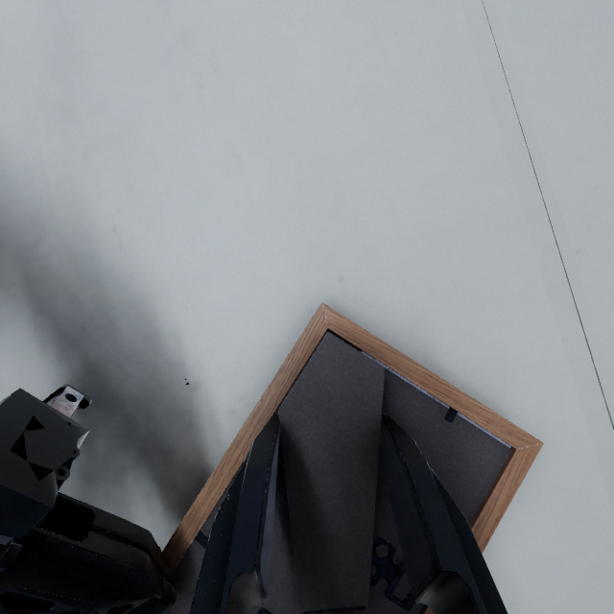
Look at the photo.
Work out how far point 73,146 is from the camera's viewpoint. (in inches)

6.2 in

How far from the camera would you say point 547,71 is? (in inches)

6.2 in

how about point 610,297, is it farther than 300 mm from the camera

no

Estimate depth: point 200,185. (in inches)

6.1 in

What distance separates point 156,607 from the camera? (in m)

0.098 m

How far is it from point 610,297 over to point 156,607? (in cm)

27.3 cm

